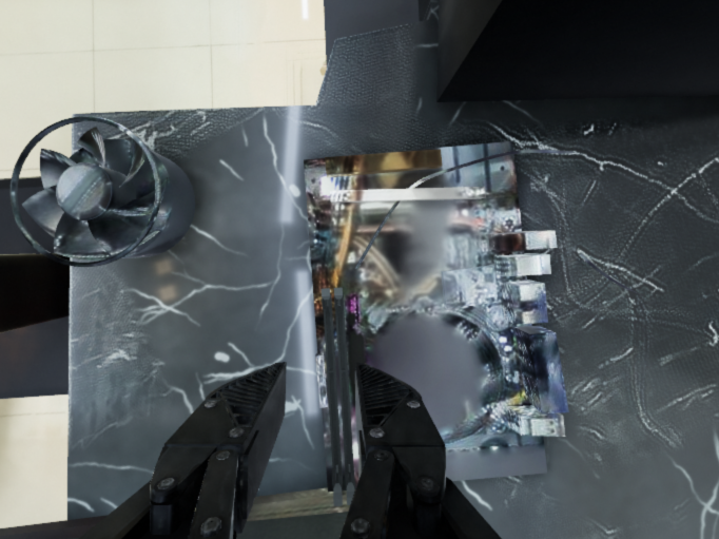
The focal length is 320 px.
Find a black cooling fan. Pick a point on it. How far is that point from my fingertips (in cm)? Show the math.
Where the fingertips would meet: at (331, 385), depth ≈ 16.6 cm
Black cooling fan: at (103, 204), depth ≈ 20.8 cm
Forward = object depth - fingertip depth = 20.8 - 16.6 = 4.2 cm
Right of the fingertips ≈ -14.9 cm
Down from the fingertips ≈ -9.7 cm
Distance = √(forward² + right² + down²) = √(4.2² + (-14.9)² + (-9.7)²) = 18.3 cm
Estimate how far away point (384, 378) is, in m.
0.15
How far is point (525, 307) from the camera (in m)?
0.24
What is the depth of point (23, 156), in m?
0.21
